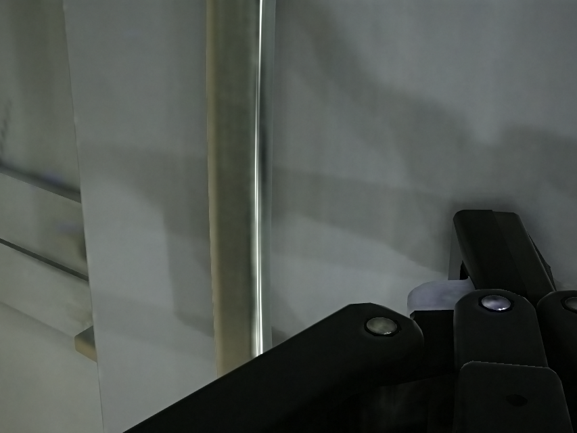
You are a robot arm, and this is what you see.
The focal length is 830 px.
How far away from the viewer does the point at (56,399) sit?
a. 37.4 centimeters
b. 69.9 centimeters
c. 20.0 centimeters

b. 69.9 centimeters

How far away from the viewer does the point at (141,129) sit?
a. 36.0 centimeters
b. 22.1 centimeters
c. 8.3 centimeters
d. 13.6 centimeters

b. 22.1 centimeters

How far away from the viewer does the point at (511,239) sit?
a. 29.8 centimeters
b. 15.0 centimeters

b. 15.0 centimeters

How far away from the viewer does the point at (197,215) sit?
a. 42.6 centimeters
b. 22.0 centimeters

b. 22.0 centimeters

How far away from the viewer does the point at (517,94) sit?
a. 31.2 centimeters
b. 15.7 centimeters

b. 15.7 centimeters

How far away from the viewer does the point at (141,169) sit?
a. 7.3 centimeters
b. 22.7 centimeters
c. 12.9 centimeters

b. 22.7 centimeters

